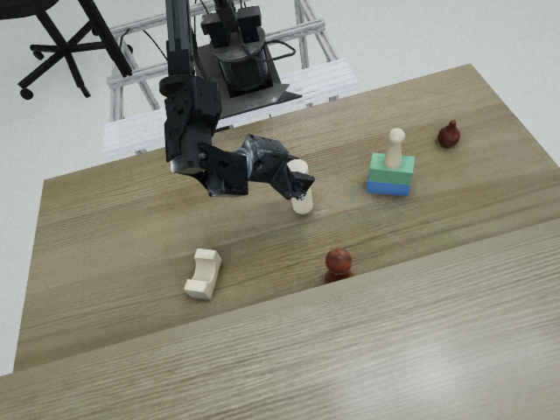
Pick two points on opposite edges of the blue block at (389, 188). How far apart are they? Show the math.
Real size ≈ 6.1 cm
Edges: (366, 183), (408, 193)
Apparent size = √((408 − 366)² + (193 − 183)²) = 43 px
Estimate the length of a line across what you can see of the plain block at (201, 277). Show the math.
Real size ≈ 6.7 cm
Edges: (196, 298), (210, 249)
Apparent size = √((210 − 196)² + (298 − 249)²) = 51 px
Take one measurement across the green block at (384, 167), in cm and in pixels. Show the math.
Real size ≈ 5.8 cm
Edges: (369, 166), (412, 171)
Apparent size = √((412 − 369)² + (171 − 166)²) = 43 px
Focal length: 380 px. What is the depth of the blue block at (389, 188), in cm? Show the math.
Depth = focal length × real size / apparent size = 380 × 6.1 / 43 = 53.9 cm
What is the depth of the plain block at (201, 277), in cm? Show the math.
Depth = focal length × real size / apparent size = 380 × 6.7 / 51 = 49.9 cm
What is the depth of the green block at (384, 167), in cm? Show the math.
Depth = focal length × real size / apparent size = 380 × 5.8 / 43 = 51.3 cm
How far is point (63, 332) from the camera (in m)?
0.519
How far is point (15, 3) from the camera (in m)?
1.651
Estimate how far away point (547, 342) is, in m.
0.307
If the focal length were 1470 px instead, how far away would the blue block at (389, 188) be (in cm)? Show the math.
Depth = focal length × real size / apparent size = 1470 × 6.1 / 43 = 208.5 cm
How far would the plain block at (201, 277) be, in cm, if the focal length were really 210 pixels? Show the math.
Depth = focal length × real size / apparent size = 210 × 6.7 / 51 = 27.6 cm
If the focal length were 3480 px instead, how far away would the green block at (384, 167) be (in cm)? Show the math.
Depth = focal length × real size / apparent size = 3480 × 5.8 / 43 = 469.4 cm
